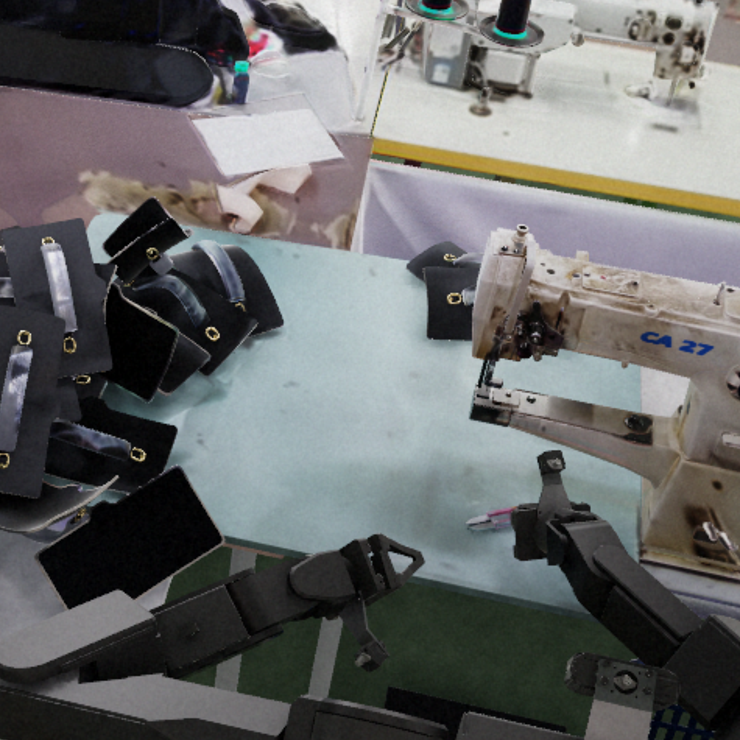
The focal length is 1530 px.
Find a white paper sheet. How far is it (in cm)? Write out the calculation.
Position in the image: (226, 142)
Opposite edges: (208, 148), (328, 134)
Apparent size = sqrt((328 - 208)**2 + (148 - 134)**2) = 121 px
Real size ~ 23.6 cm
Depth = focal length * real size / apparent size = 1530 * 23.6 / 121 = 298.4 cm
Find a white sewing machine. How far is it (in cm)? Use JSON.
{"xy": [567, 317], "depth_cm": 193.6}
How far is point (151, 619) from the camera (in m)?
1.55
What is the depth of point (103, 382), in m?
2.21
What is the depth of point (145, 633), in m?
1.55
